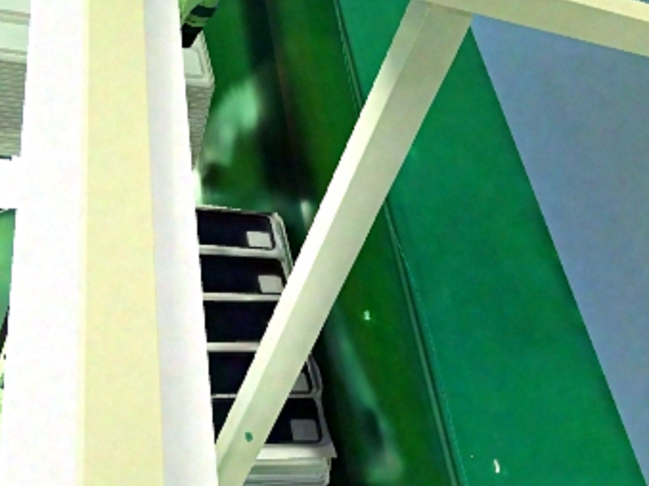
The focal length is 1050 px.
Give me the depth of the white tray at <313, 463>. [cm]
152.5
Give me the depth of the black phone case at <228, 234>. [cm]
180.7
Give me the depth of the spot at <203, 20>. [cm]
160.9
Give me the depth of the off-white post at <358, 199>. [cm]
101.8
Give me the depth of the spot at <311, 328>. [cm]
115.1
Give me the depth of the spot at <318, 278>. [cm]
109.3
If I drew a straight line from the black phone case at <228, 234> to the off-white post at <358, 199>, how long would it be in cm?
81.3
